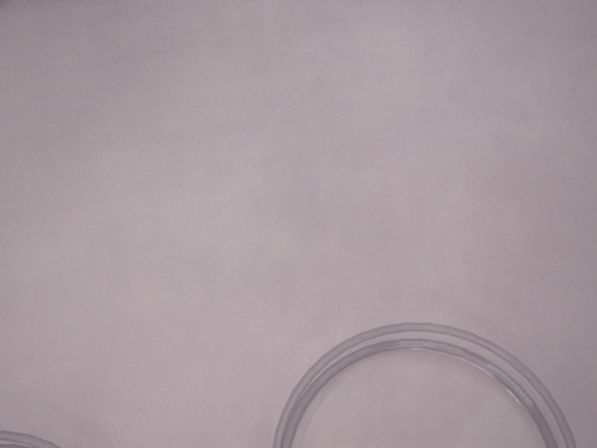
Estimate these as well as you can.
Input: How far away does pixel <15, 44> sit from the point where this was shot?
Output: 31.5 centimeters
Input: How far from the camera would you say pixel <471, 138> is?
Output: 29.9 centimeters
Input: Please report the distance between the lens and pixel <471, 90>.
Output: 30.8 centimeters
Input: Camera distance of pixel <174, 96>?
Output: 30.5 centimeters
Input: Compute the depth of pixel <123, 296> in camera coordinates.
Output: 27.2 centimeters
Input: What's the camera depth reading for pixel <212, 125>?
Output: 30.0 centimeters
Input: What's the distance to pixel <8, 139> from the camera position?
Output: 29.7 centimeters
